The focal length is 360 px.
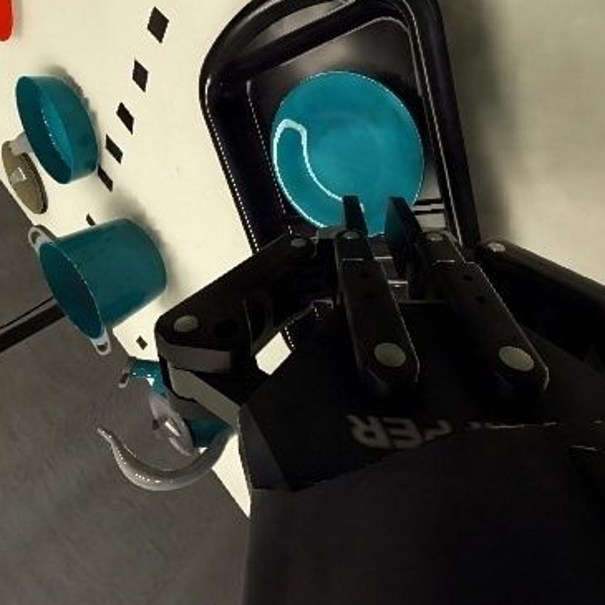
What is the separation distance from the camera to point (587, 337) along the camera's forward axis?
0.113 m

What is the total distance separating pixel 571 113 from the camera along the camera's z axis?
0.454 feet

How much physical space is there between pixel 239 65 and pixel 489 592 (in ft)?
0.754

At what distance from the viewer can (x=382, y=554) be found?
0.042 m

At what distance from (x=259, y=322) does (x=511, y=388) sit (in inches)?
2.63

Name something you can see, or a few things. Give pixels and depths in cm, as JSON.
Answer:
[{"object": "teal pot", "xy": [83, 285], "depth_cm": 43.0}, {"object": "small teal frying pan", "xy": [42, 98], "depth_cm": 35.6}, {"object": "teal cookware", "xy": [151, 478], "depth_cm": 36.0}]

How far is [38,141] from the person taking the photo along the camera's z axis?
0.383m

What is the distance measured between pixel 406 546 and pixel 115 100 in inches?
15.00

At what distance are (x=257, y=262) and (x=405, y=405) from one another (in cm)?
5.6

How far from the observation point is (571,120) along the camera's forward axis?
14.0 centimetres

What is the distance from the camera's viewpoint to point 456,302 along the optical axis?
9.1 centimetres

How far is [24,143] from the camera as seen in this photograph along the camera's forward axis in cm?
39.6

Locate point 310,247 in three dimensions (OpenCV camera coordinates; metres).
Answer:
(0.002, -0.022, 0.117)

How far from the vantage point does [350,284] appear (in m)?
0.094

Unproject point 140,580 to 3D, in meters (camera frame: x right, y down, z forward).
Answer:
(-0.350, 0.543, 0.939)
